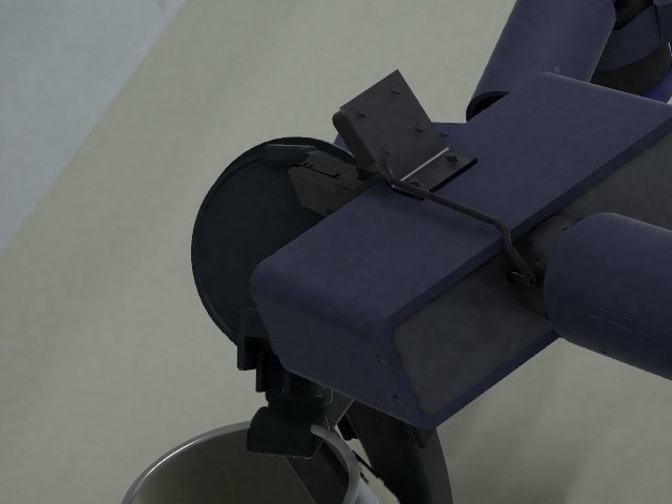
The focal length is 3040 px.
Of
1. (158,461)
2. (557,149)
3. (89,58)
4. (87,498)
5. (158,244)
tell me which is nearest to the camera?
(557,149)

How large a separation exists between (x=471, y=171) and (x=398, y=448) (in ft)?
0.756

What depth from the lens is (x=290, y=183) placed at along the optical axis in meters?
1.197

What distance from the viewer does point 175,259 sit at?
66.82 inches

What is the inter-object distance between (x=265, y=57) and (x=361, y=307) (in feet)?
2.749

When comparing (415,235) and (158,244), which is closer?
(415,235)

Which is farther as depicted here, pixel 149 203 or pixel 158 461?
pixel 149 203

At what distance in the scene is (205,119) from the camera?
1811mm

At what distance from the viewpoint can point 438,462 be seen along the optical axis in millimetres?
1305

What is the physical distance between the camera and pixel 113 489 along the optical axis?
1542 millimetres

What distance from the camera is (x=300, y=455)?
3.944 feet

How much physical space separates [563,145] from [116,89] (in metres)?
0.815

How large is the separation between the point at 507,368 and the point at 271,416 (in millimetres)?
189

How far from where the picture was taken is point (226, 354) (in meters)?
1.612

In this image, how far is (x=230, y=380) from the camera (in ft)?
5.223

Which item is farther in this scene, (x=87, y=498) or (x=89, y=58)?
(x=89, y=58)

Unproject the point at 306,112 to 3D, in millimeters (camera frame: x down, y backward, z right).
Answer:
(-82, -1787, -18)

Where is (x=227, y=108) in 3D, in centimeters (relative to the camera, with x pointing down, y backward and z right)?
(-8.5, -181.4, -6.5)

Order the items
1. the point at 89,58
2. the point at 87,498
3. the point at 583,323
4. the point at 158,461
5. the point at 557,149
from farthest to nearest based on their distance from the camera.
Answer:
1. the point at 89,58
2. the point at 87,498
3. the point at 158,461
4. the point at 557,149
5. the point at 583,323

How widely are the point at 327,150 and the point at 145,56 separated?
2.308 feet

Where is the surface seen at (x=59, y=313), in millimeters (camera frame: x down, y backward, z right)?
(34, -1684, -153)

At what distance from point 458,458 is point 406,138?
0.423 metres

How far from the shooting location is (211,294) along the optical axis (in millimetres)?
1215
